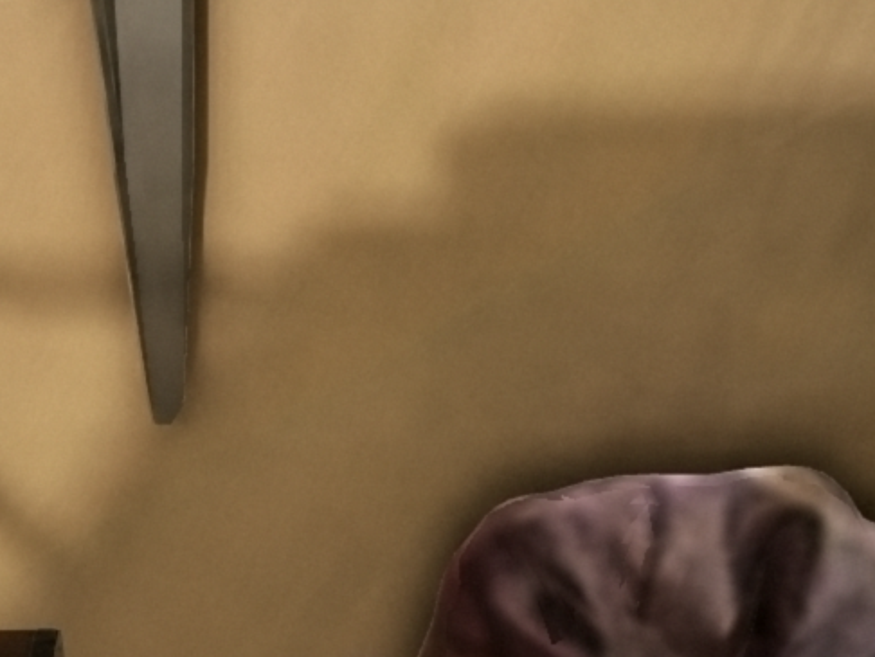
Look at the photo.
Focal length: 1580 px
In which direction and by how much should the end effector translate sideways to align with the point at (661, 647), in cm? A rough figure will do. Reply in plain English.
The lateral shift required before the jaws line up with the point at (661, 647) is 3 centimeters right.
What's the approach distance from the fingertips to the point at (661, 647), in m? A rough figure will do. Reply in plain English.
In the gripper's forward direction, the gap from the tips to the point at (661, 647) measures 0.04 meters.
